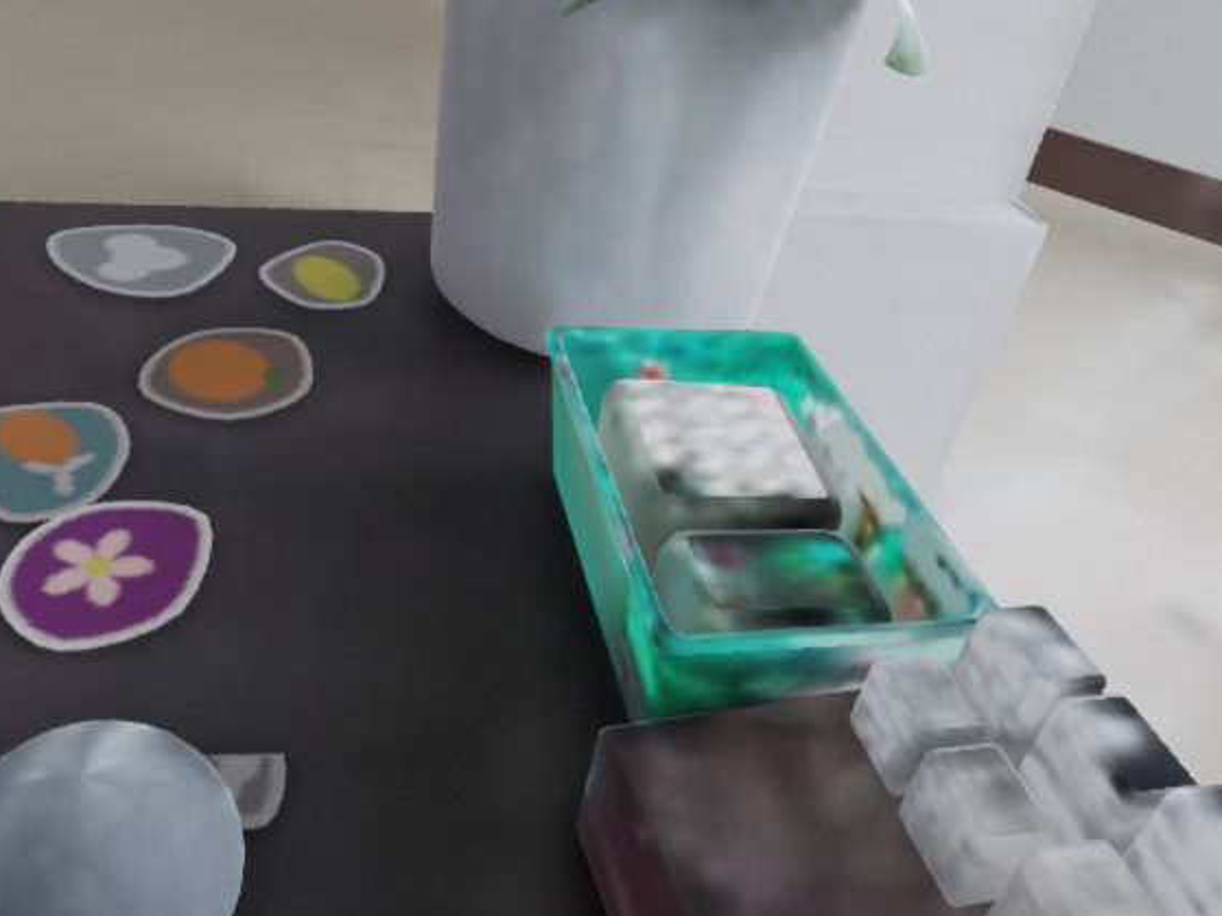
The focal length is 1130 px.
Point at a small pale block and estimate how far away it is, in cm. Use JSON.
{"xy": [962, 814], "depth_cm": 22.5}
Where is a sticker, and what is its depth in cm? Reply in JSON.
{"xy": [311, 276], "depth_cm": 48.4}
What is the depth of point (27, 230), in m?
0.482
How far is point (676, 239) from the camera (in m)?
0.421
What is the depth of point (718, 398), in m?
0.366
